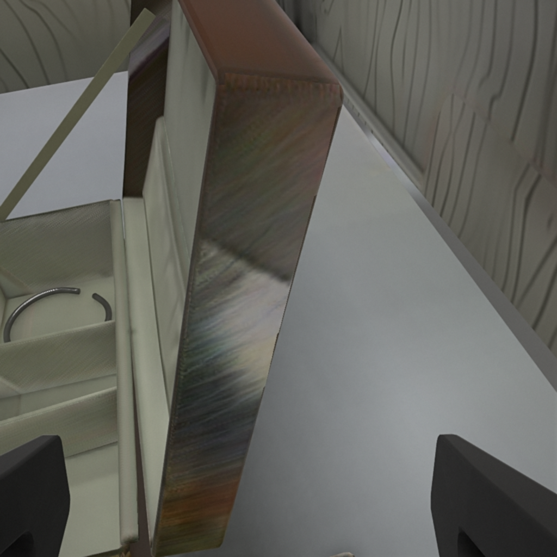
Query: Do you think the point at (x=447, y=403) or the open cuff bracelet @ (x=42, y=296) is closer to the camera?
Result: point at (x=447, y=403)
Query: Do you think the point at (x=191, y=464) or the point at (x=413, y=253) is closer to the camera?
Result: point at (x=191, y=464)
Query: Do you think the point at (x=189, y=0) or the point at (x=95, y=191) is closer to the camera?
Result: point at (x=189, y=0)
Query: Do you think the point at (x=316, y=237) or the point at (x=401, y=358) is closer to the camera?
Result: point at (x=401, y=358)
